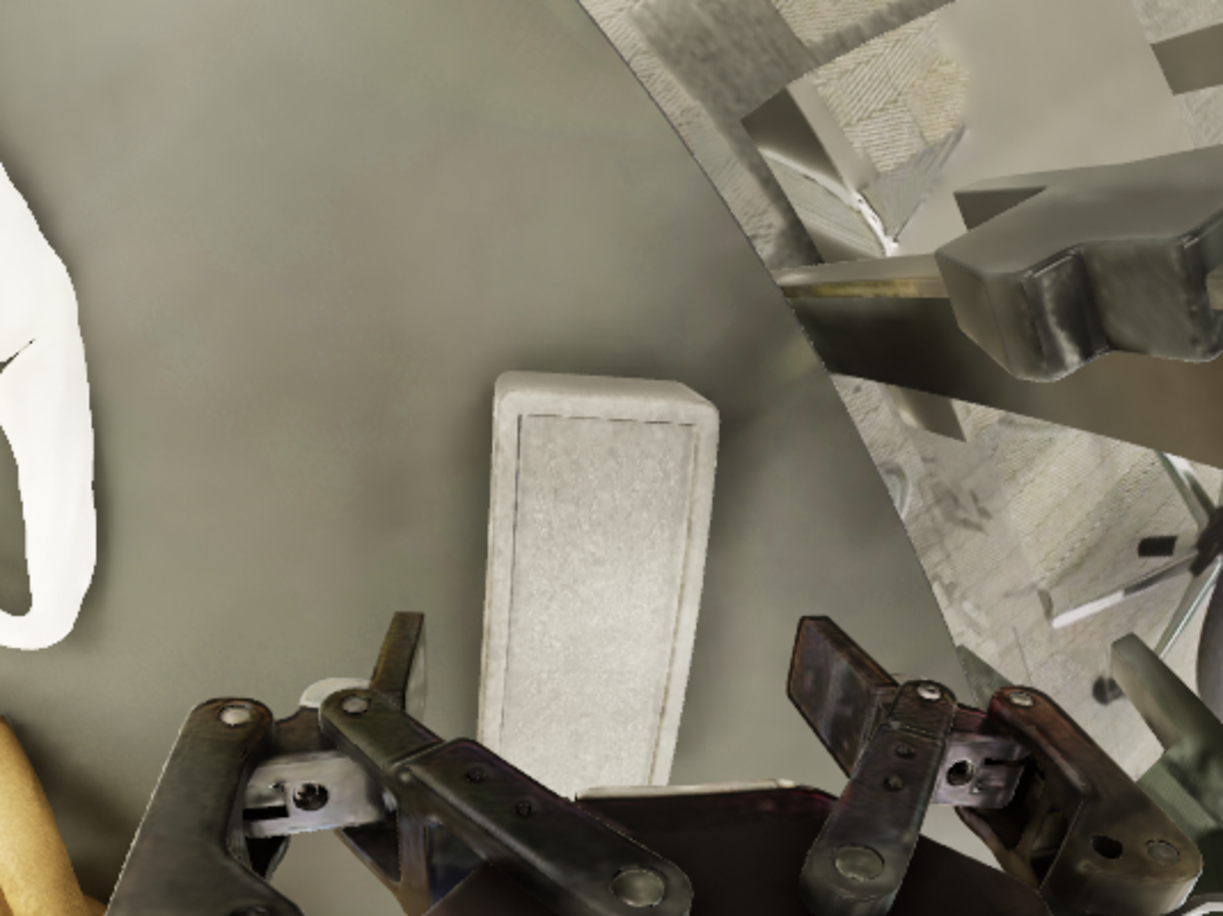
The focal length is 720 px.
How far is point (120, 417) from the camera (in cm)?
17.8
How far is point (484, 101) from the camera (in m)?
0.165
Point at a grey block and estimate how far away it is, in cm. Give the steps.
Position in the image: (644, 461)
Edge pixels: (485, 581), (700, 595)
Size in the image = √((700 - 485)² + (595 - 581)²) = 215 px
Real size ≈ 5.0 cm
Depth = focal length · real size / size in the image = 720 · 5.0 / 215 = 16.7 cm
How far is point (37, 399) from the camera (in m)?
0.161
